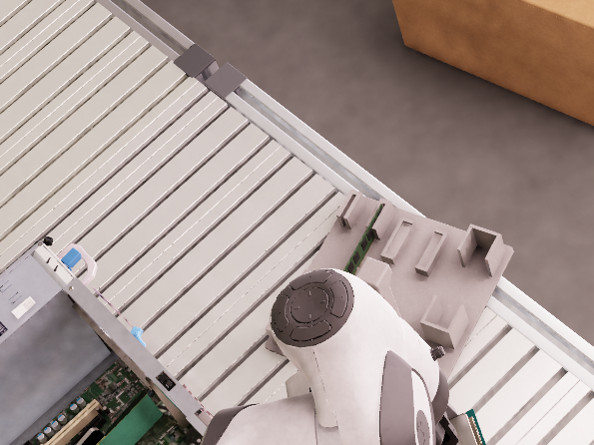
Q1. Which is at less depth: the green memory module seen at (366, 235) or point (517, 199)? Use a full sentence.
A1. Between the green memory module seen at (366, 235) and point (517, 199), the one that comes first in depth is the green memory module seen at (366, 235).

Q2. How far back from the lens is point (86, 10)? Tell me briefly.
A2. Along the camera's viewing axis, point (86, 10) is 2.08 metres out.

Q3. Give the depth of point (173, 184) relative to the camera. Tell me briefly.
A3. Point (173, 184) appears at a camera distance of 1.88 metres.

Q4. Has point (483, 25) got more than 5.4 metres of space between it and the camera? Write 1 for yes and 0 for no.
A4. 0

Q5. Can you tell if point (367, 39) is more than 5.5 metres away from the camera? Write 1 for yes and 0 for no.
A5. 0

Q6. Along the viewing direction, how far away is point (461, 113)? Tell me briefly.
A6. The camera sees point (461, 113) at a depth of 2.84 metres.

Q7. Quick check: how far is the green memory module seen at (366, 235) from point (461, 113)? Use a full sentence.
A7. The distance from the green memory module seen at (366, 235) to point (461, 113) is 1.14 metres.

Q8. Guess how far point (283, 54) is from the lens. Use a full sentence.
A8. In this image, the depth of point (283, 54) is roughly 3.01 metres.

